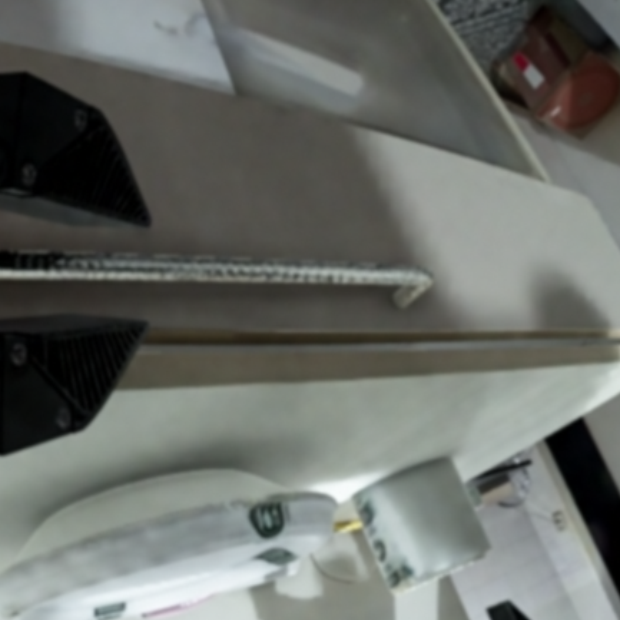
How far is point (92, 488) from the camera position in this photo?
0.32 m

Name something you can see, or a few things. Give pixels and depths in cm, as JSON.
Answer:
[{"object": "reddish-brown box", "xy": [544, 73], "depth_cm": 166.4}]

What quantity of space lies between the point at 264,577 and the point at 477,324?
14.04 inches

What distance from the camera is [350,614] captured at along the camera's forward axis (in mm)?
669

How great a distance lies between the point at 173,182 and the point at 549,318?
0.851 feet

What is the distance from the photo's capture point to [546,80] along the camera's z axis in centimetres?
166.2

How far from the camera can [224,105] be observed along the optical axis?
1.179 feet

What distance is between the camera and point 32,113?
13.1 cm

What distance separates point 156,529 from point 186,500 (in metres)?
0.03

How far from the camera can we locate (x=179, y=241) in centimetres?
28.6

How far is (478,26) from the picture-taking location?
1650 millimetres

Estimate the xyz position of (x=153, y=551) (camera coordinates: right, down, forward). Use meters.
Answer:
(-0.067, 0.102, 0.282)

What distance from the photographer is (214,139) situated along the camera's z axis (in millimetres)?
338

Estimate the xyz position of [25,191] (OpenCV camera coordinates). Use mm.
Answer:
(-57, -24, 132)
